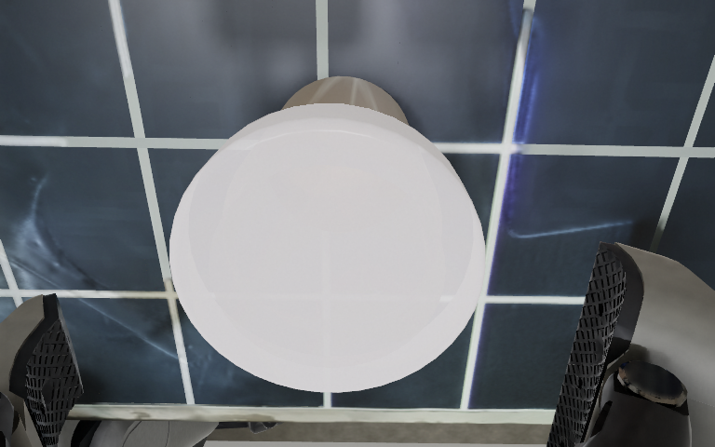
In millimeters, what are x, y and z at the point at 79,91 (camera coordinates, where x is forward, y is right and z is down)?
(235, -143, -68)

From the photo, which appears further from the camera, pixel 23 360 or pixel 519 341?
pixel 519 341

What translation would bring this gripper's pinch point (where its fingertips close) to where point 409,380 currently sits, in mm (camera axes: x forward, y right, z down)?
(195, 44, 94)

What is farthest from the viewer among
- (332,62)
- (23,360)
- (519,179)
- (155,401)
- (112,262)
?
(155,401)

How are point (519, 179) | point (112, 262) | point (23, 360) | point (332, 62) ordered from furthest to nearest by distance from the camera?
1. point (112, 262)
2. point (519, 179)
3. point (332, 62)
4. point (23, 360)

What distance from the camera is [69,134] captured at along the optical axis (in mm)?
245

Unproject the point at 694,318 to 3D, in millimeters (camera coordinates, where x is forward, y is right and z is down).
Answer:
(67, 49, 14)

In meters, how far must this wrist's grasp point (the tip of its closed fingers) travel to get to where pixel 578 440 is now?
0.068

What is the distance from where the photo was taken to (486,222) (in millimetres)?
267

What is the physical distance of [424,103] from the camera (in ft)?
0.778

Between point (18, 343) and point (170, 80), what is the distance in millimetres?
177

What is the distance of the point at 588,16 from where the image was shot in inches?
8.62

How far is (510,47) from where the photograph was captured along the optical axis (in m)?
0.225

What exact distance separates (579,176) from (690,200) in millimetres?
68

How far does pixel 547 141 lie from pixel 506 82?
0.132 ft

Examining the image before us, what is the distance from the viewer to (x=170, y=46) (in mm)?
225

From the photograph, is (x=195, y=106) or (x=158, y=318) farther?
(x=158, y=318)

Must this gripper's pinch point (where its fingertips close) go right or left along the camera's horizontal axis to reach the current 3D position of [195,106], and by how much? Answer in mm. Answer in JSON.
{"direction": "left", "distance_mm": 77}

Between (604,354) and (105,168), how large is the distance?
0.844ft

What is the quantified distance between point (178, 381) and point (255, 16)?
246 millimetres

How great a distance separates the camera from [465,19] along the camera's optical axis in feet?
0.721

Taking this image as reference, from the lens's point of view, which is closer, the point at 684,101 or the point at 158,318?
the point at 684,101

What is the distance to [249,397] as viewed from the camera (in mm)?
327

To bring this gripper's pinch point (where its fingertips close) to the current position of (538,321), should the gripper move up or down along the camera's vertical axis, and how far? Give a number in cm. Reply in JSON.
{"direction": "down", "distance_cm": 4.8}

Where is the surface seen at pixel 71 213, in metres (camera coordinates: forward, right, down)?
(0.265, -0.166, -0.006)

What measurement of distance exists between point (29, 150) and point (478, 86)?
0.244 m

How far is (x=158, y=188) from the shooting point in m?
0.258
